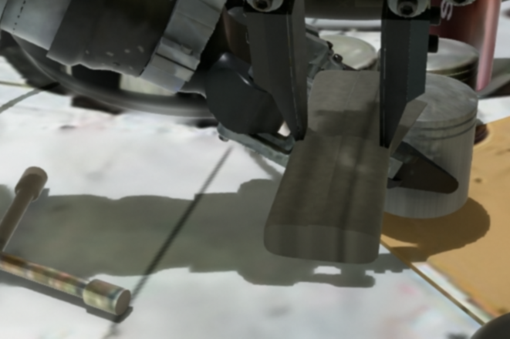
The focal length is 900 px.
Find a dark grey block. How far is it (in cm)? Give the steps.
Location: (342, 116)
Edges: (291, 151), (387, 182)
Apparent size = √((387 − 291)² + (182 − 151)²) = 101 px
True size ≈ 3.1 cm
Depth = focal length × true size ÷ apparent size = 900 × 3.1 ÷ 101 = 27.6 cm
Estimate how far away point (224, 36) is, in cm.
40.4
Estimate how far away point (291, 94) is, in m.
0.259
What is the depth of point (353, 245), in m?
0.236
